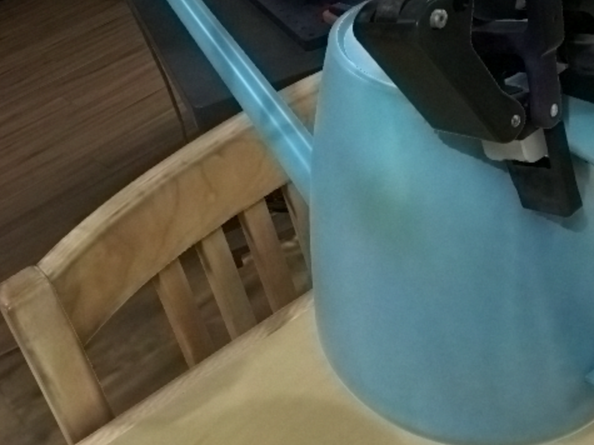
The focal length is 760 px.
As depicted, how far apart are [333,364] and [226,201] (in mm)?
237

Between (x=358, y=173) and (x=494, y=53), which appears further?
(x=358, y=173)

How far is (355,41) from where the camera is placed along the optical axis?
31.1cm

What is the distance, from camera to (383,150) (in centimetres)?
29.3

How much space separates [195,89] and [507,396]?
55.3 cm

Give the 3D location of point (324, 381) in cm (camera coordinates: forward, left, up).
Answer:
(52.3, -1.6, -10.3)

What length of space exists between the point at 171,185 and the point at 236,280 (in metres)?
0.108

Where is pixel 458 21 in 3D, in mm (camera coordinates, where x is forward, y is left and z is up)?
(219, -45, 57)

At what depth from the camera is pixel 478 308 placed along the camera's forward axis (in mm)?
310

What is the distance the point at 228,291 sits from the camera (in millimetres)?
621

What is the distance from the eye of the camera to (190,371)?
1.808ft

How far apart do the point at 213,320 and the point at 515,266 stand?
1.426 metres

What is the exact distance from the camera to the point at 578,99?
0.288 meters

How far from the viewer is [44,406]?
1.571 m

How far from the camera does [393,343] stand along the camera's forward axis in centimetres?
33.5

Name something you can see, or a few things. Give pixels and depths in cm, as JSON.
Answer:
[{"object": "dining chair", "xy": [76, 265], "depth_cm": 50.8}, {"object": "blue watering can", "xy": [482, 321], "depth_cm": 31.3}]
